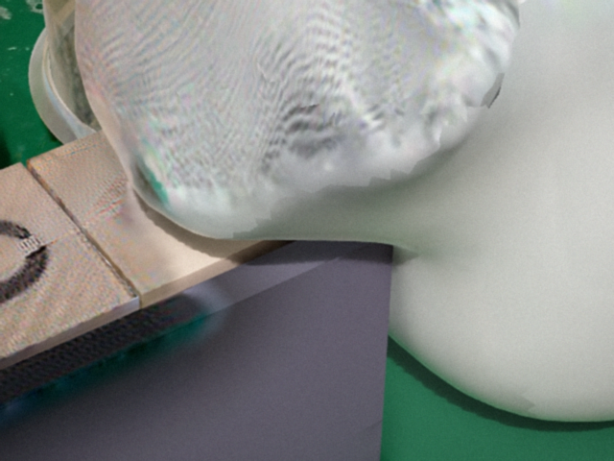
Q: How far is the spot at column 611, row 21 from me, looking through this camera?
A: 13.2 inches.
Q: Do you think the spot at column 302, row 359 or the spot at column 345, row 9 is closer to the camera?
A: The spot at column 345, row 9.
Q: From this vantage point, how far off is the spot at column 295, row 300?
A: 14.9 inches.
